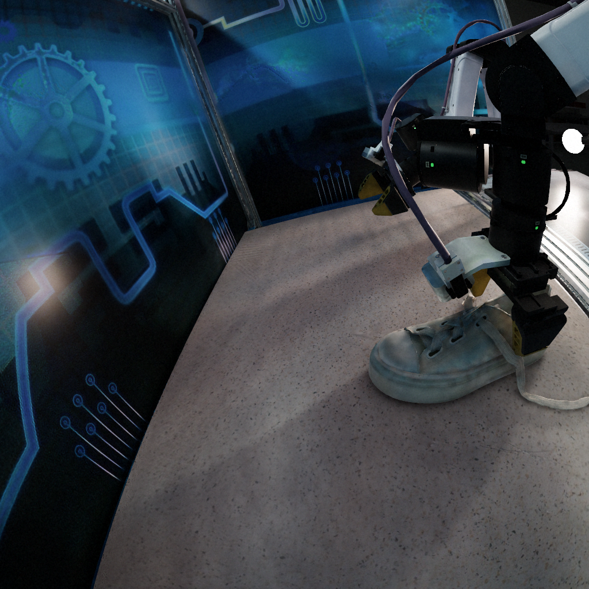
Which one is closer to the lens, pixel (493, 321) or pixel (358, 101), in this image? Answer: pixel (493, 321)
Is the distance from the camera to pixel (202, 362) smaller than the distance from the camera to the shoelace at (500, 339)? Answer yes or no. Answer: No
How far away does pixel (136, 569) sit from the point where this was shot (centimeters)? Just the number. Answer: 19.2
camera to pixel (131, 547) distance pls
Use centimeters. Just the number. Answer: 21.7
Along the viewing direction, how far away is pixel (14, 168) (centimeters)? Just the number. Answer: 21.8
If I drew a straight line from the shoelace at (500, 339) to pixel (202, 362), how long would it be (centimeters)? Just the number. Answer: 44.8
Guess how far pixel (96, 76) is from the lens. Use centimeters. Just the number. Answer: 34.3
